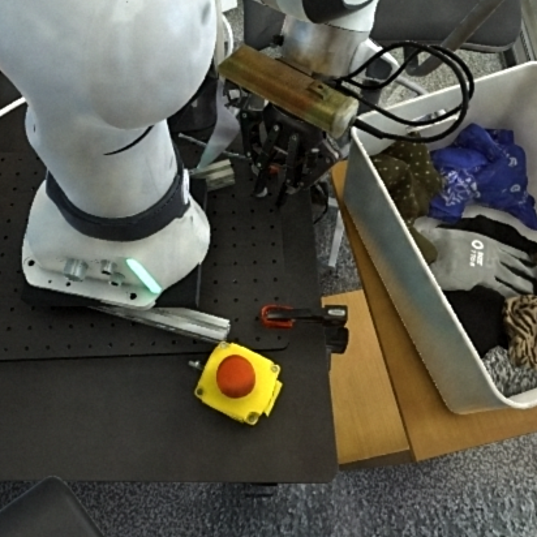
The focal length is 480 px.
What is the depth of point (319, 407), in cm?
55.5
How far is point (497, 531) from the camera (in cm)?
114.5
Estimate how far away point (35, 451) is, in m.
0.540
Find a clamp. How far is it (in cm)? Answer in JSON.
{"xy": [335, 342], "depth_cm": 62.5}
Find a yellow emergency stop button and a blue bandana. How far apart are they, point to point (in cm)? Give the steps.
Yellow emergency stop button: at (253, 379), depth ≈ 46.5 cm
Blue bandana: at (484, 172), depth ≈ 69.0 cm
Difference across the image ≈ 41.6 cm
Depth difference = 69.0 - 46.5 = 22.5 cm
Distance = √(difference across the image² + depth difference²) = √(41.6² + 22.5²) = 47.3 cm
